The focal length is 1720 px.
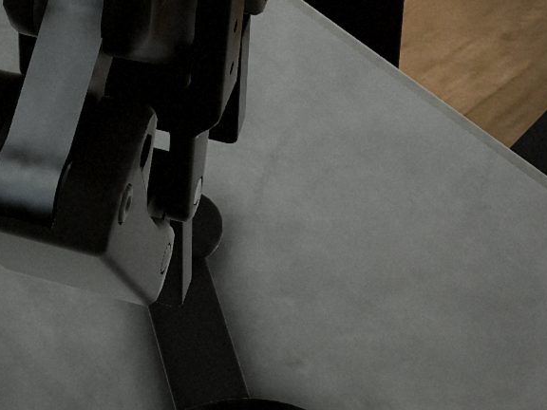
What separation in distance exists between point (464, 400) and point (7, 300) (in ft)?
0.347

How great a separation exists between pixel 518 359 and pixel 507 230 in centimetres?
3.7

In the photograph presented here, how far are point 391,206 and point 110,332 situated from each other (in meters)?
0.075

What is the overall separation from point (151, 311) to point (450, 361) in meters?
0.067

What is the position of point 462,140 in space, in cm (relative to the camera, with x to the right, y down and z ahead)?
(4.7, -1.6, 42.5)

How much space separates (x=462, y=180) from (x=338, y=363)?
6.2cm

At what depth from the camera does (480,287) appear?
396mm

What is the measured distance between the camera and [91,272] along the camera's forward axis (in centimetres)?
25.8

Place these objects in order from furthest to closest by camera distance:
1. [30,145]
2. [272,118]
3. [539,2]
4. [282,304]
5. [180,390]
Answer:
[539,2]
[272,118]
[282,304]
[180,390]
[30,145]

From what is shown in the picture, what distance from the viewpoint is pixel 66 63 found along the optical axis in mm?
240

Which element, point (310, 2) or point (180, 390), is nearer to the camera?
point (180, 390)

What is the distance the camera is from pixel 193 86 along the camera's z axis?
27.7cm

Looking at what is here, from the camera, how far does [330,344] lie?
385 mm

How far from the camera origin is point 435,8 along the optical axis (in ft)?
5.822

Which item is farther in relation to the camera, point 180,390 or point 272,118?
point 272,118

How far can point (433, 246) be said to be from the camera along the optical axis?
0.404 meters

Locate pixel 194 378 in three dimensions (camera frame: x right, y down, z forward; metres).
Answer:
(-0.017, 0.037, 0.367)

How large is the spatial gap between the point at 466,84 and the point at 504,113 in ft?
0.168

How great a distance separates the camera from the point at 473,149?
42.3cm

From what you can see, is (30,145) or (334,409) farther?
(334,409)

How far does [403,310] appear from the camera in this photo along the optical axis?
1.285ft

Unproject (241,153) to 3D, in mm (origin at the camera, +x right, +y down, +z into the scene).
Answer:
(-8, -13, 422)

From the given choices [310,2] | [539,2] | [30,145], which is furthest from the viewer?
[539,2]
